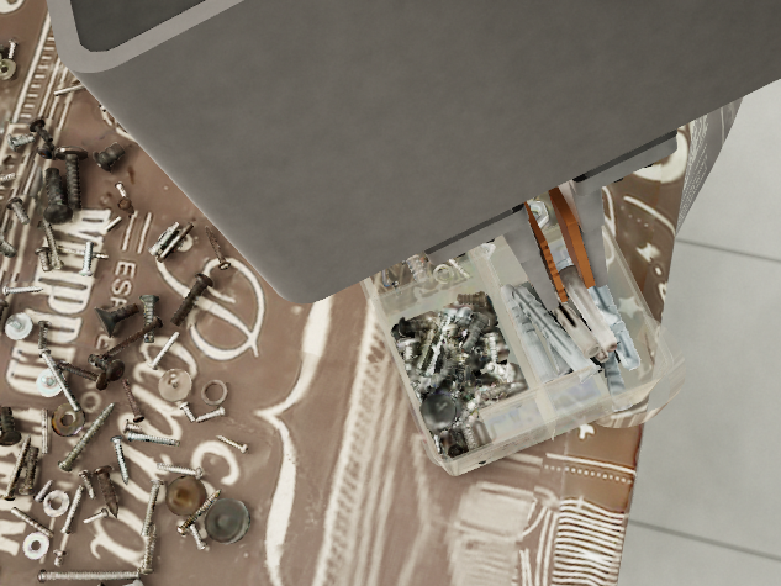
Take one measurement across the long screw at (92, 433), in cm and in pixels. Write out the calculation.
Physical size ~ 2.7 cm
Opposite edges: (61, 469), (113, 410)
Size in the image = sqrt((113 - 61)**2 + (469 - 410)**2) = 79 px
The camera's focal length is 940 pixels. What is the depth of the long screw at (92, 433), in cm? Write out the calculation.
Distance from the camera = focal length * physical size / size in the image = 940 * 2.7 / 79 = 32.1 cm
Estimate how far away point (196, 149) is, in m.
0.170
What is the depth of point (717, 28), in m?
0.189
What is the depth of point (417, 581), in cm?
32.1
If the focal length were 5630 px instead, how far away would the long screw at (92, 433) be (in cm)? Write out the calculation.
Distance from the camera = focal length * physical size / size in the image = 5630 * 2.7 / 79 = 192.4 cm
